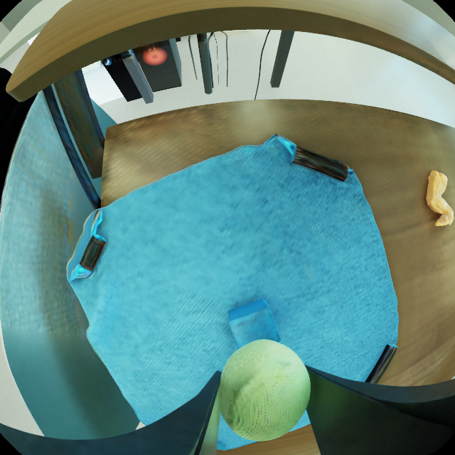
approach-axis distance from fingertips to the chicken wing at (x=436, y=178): 104mm
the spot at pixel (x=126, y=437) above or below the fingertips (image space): Below
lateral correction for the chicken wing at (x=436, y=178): Right
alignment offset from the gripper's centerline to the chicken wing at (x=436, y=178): Right by 230mm, then up by 108mm
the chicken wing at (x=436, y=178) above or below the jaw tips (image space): Above
